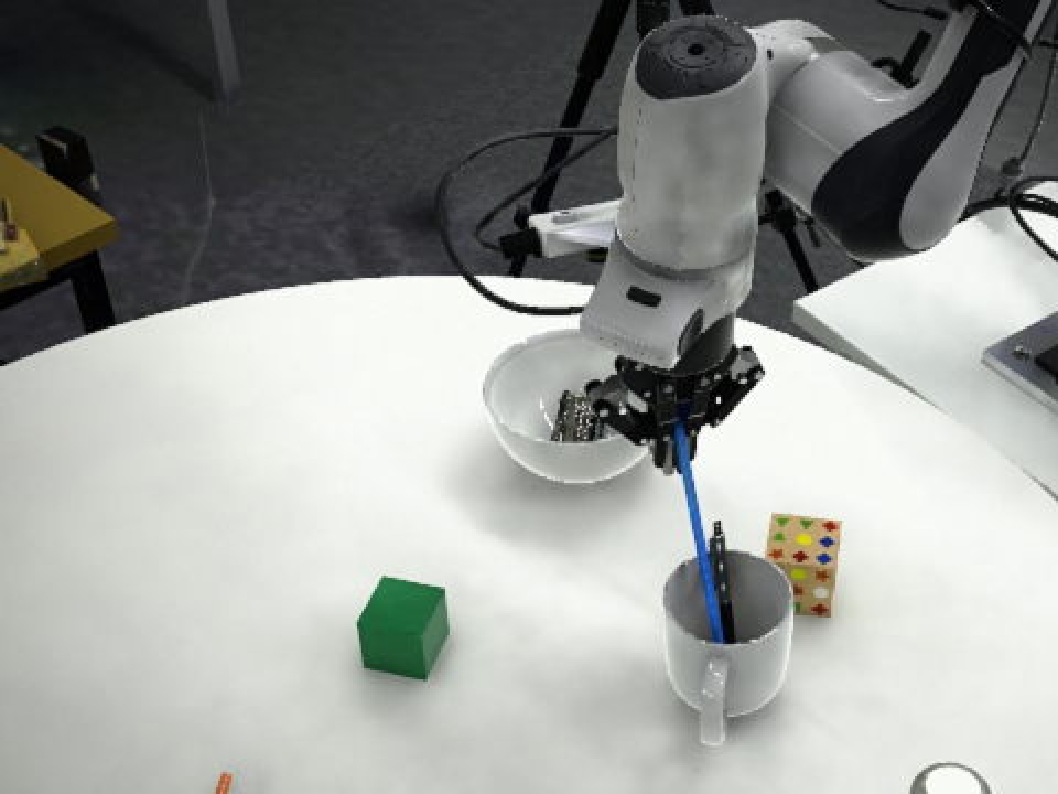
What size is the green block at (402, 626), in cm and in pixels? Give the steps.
Physical size ≈ 6.8 cm
Edges: (393, 674), (412, 582)
Size in pixels = √((412 − 393)² + (674 − 582)²) = 94 px
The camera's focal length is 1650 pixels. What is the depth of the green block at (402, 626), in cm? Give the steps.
Depth = focal length × physical size ÷ size in pixels = 1650 × 6.8 ÷ 94 = 119.4 cm
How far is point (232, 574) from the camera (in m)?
1.286
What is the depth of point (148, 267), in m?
2.865
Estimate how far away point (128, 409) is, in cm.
143.7
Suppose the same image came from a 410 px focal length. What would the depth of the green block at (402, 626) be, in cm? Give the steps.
Depth = focal length × physical size ÷ size in pixels = 410 × 6.8 ÷ 94 = 29.7 cm
